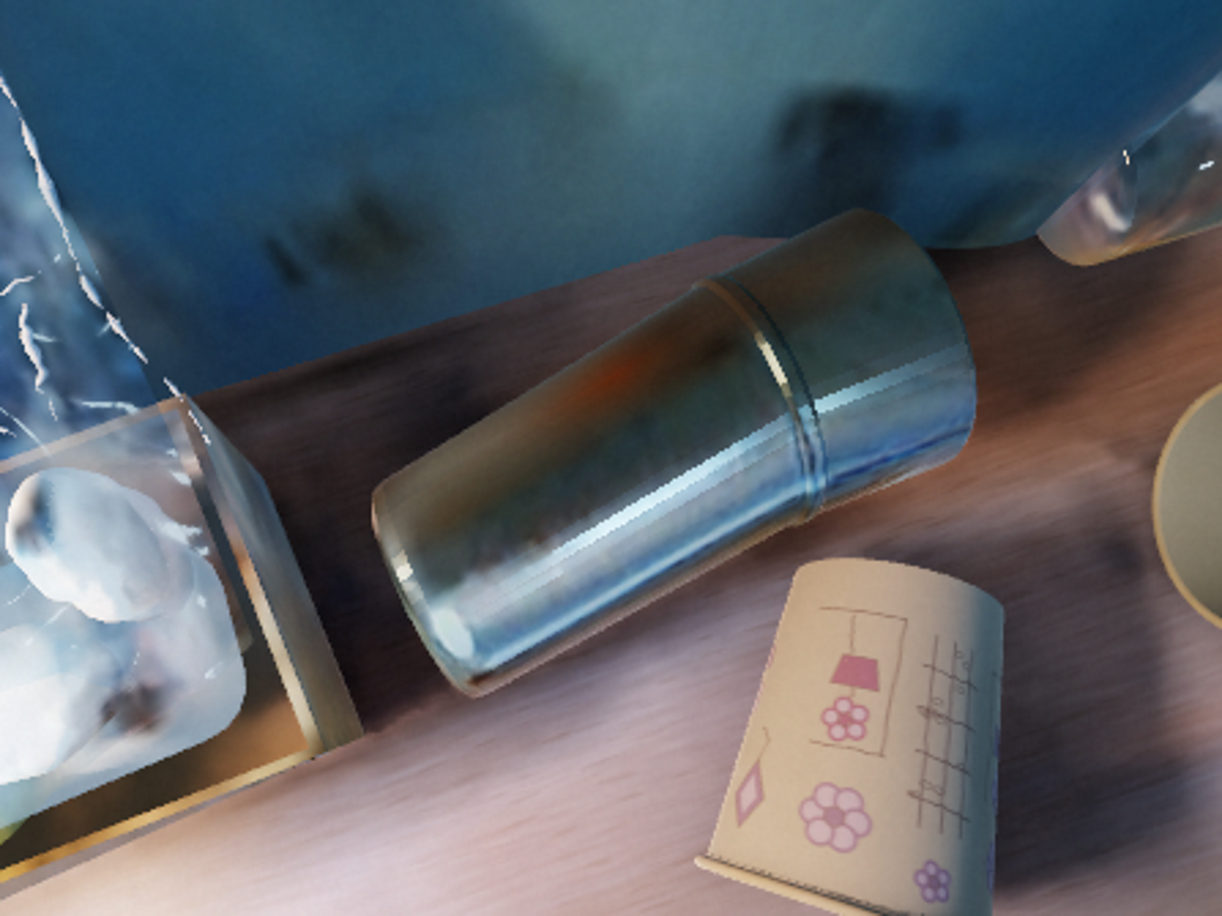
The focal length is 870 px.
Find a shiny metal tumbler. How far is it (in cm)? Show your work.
Location: (777, 370)
Edges: (530, 513), (956, 306)
Size in the image = √((956 − 530)² + (513 − 306)²) = 474 px
Real size ≈ 11.3 cm
Distance = focal length × real size / size in the image = 870 × 11.3 / 474 = 20.7 cm
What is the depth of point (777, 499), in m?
0.220
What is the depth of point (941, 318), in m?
0.207
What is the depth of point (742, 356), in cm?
20.7
